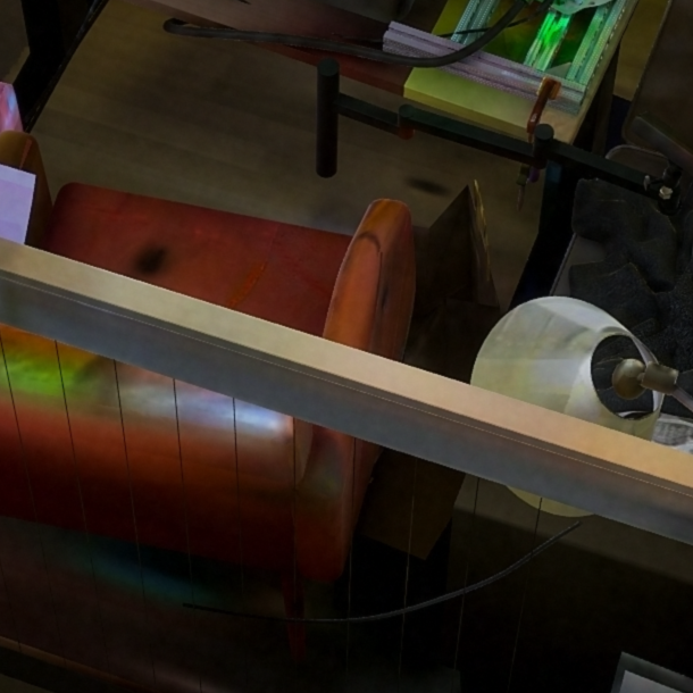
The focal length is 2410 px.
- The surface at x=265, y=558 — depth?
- 395 cm.
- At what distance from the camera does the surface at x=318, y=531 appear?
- 372 cm.
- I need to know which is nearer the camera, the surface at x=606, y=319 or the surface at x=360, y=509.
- The surface at x=606, y=319.
